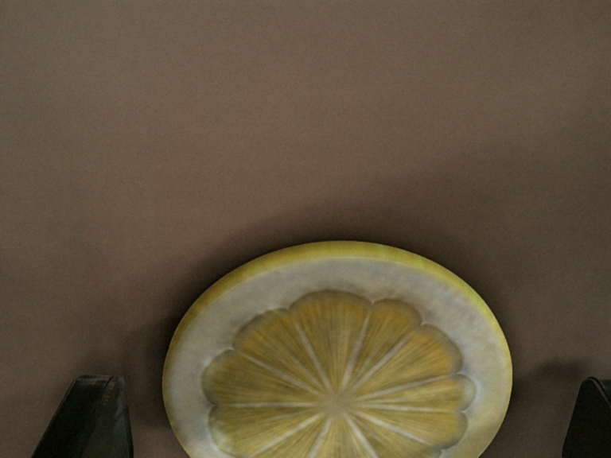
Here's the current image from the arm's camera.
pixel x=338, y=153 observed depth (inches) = 3
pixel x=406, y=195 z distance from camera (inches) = 3
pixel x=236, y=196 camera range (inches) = 3
